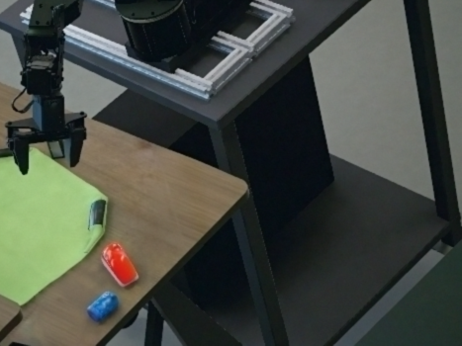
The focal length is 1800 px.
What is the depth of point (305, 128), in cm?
300.2
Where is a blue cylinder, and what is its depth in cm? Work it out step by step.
Position in the image: (108, 298)
Edge pixels: (91, 317), (115, 295)
Apparent size = sqrt((115 - 91)^2 + (317 - 295)^2) = 33 px
Real size: about 4.0 cm
Distance = focal length * real size / apparent size = 1800 * 4.0 / 33 = 218.2 cm
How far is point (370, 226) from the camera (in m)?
3.020
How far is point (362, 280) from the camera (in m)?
2.932
